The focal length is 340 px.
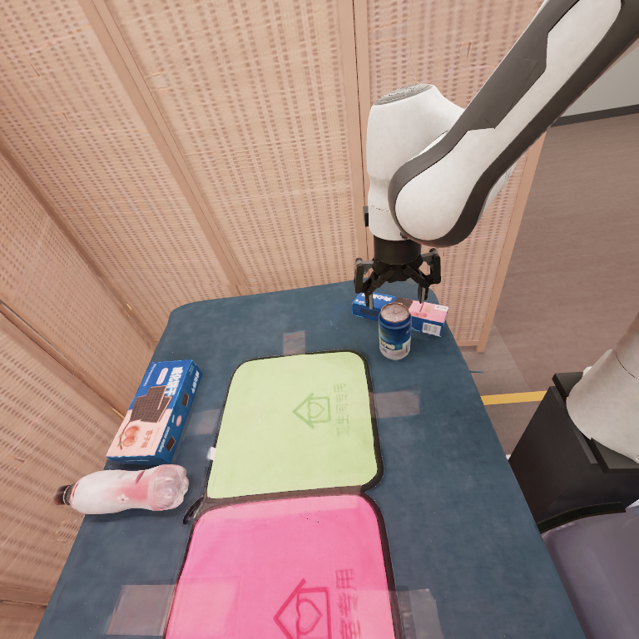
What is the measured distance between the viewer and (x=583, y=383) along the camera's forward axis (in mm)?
546

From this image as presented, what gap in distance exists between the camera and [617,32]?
21.2 centimetres

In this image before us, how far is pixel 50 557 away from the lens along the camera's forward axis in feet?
3.175

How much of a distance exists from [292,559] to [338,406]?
25.1 cm

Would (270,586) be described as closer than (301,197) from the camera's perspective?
Yes

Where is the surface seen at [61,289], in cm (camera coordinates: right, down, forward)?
(-85.2, -9.7, 110.7)

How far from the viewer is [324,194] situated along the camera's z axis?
1.086 m

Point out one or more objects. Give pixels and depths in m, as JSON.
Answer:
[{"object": "green mat", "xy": [343, 405], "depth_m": 0.641}, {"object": "blue drink can", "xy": [395, 329], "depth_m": 0.635}]

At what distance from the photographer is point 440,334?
2.371 feet

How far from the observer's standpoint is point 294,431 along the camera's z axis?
618 millimetres

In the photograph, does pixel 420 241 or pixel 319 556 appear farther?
pixel 319 556

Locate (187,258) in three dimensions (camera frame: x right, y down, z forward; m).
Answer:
(-0.525, -0.243, 1.336)

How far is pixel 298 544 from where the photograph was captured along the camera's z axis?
1.607 ft

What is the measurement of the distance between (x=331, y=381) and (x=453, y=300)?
87.5cm

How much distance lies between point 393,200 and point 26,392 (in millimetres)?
1009

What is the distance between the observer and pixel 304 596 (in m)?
0.447

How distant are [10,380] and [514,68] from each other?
1111 mm

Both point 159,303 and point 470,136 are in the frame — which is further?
point 159,303
